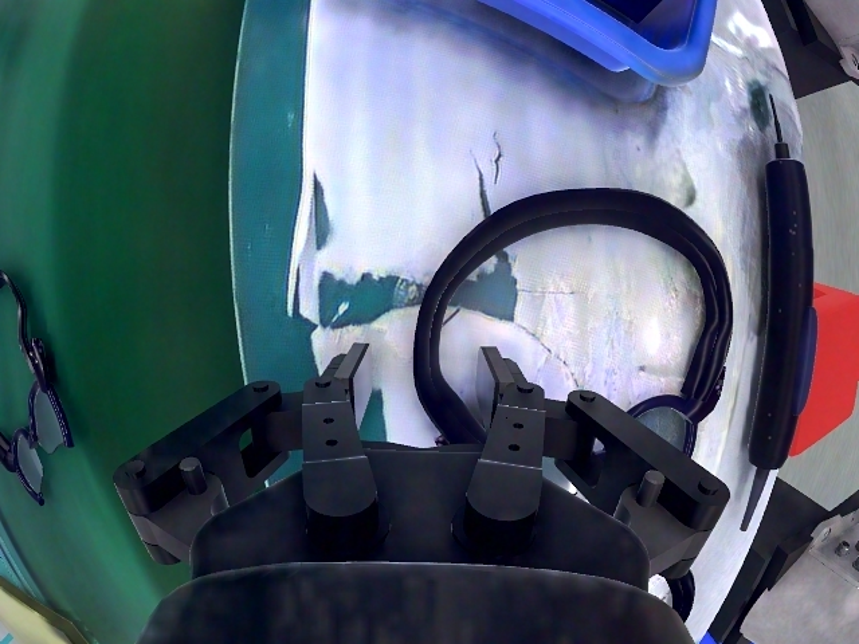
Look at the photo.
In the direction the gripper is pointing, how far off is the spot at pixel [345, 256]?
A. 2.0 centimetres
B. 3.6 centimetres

A

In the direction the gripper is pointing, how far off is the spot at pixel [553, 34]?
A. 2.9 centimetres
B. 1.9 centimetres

A

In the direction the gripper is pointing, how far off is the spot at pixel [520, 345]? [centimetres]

1.7 centimetres.

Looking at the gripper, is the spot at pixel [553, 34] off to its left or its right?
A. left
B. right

B

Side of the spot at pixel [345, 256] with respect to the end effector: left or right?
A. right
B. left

B

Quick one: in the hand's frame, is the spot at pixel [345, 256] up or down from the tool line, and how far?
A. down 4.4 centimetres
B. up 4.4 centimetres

B

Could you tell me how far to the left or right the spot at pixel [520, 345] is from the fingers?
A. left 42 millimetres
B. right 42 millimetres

B

